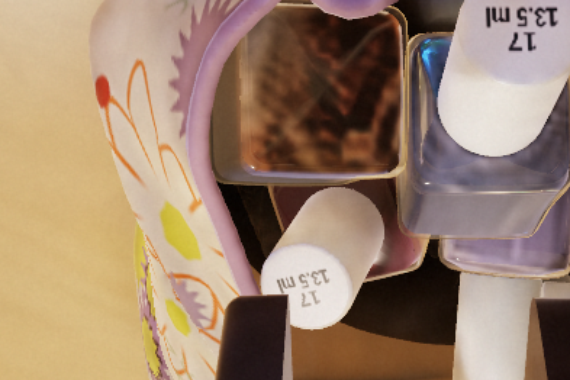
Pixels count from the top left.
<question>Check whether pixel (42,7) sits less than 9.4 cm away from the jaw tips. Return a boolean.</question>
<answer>false</answer>
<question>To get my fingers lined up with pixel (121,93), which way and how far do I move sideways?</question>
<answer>left 4.8 cm</answer>
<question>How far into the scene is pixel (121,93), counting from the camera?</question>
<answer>18.6 cm</answer>
